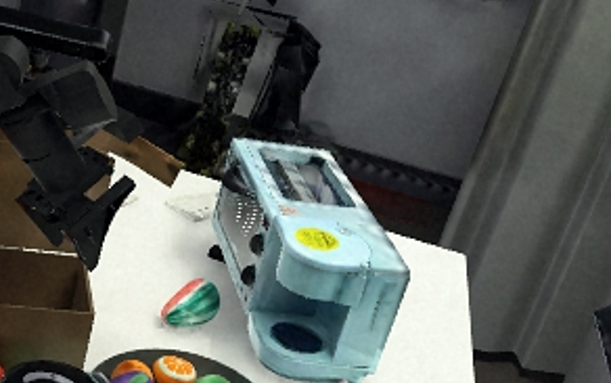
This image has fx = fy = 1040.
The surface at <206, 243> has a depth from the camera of six feet.
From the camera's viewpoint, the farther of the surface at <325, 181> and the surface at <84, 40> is the surface at <325, 181>.
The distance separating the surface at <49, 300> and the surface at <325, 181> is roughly two feet.
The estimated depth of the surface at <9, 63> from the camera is four feet.
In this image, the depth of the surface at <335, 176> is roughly six feet.
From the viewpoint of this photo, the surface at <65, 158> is four feet away.
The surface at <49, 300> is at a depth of five feet.
